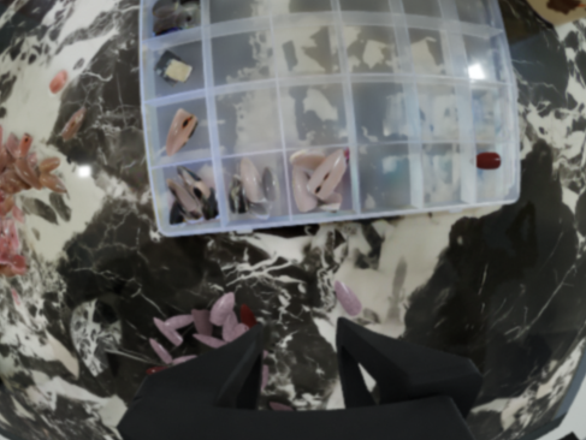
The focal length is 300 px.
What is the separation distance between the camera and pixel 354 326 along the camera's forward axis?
0.345 ft

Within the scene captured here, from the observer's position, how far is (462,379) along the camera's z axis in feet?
0.17

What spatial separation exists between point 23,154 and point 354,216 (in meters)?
0.21

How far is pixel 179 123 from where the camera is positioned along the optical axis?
0.14 meters

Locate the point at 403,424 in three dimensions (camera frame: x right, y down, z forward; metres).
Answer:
(0.021, 0.039, 0.044)

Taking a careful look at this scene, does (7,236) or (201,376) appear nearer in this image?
(201,376)

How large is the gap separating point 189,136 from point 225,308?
9.7cm

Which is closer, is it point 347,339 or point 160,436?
point 160,436

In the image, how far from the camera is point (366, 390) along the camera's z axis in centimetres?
10.0

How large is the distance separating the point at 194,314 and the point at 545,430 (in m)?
0.47

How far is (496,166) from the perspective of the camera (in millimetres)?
144

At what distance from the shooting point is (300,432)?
4.5 cm

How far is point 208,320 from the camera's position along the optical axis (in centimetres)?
16.5

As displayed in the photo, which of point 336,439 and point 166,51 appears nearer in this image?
point 336,439

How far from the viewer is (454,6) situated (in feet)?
0.37

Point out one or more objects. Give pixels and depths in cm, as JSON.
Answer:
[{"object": "false nail", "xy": [254, 179], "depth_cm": 14.4}, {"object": "clear compartment box", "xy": [418, 130], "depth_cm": 13.1}]

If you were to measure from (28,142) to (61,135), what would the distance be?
3.5 centimetres

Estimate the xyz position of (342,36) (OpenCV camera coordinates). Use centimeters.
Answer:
(2.3, -8.5, 11.9)
